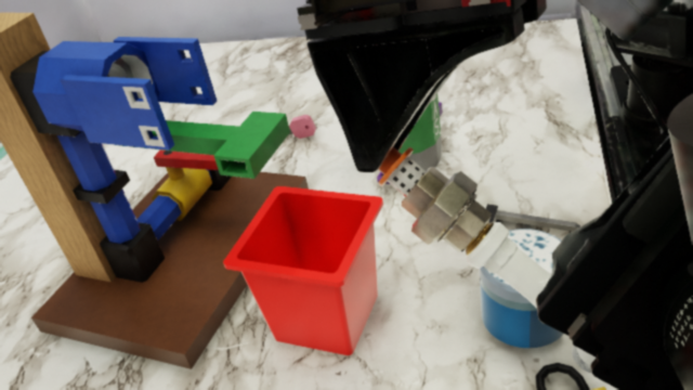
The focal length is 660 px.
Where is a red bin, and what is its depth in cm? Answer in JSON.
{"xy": [290, 277], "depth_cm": 43.5}
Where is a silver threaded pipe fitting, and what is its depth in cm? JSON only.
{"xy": [455, 206], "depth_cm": 33.8}
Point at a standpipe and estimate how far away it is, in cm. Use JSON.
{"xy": [158, 288], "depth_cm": 55.1}
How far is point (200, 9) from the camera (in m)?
1.004
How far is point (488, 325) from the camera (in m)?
0.478
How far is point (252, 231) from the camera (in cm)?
47.6
